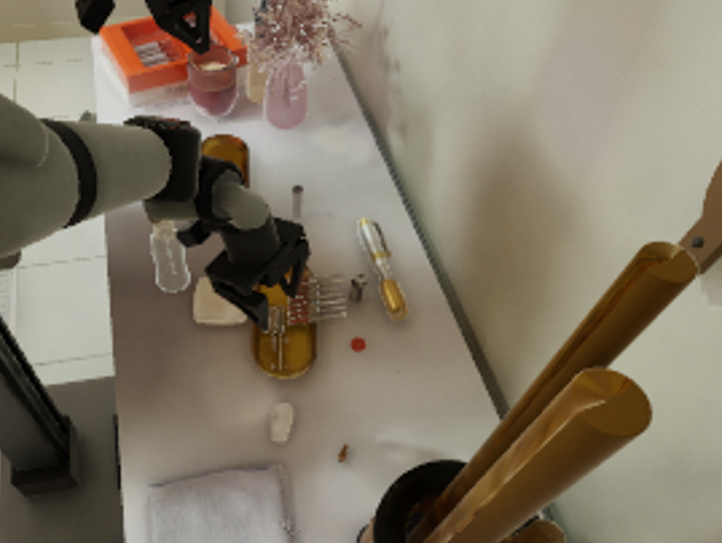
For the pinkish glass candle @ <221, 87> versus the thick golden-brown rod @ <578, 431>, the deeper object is the pinkish glass candle.
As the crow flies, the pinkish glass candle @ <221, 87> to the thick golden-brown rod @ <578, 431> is 91.5 cm.
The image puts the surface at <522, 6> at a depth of 69.8 cm.
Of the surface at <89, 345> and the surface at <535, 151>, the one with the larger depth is the surface at <89, 345>.
